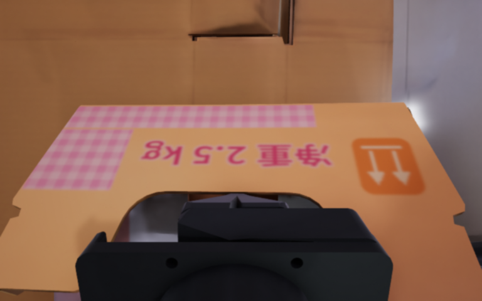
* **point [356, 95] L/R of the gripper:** right
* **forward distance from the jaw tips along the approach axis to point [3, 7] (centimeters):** 16.5
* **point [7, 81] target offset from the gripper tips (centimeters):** 22.6 to the left, 5.9 up and 14.4 forward
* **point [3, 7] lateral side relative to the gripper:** left
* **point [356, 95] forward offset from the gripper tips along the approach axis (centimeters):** 11.1
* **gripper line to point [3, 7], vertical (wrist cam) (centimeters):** 12.8 up
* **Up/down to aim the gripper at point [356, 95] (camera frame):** up
